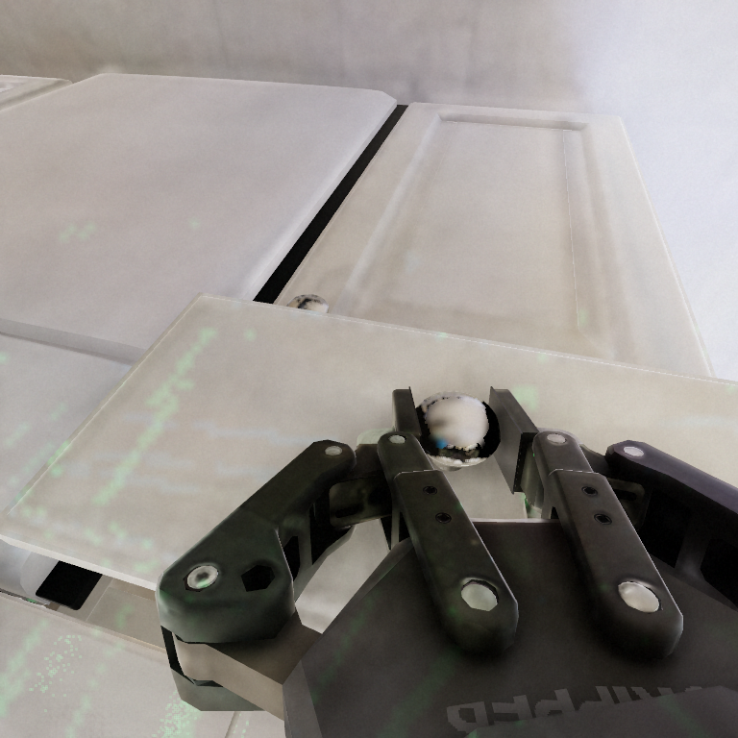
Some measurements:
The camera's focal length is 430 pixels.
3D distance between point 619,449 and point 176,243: 369 mm
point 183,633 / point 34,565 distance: 184 mm
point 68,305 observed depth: 313 mm
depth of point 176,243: 371 mm
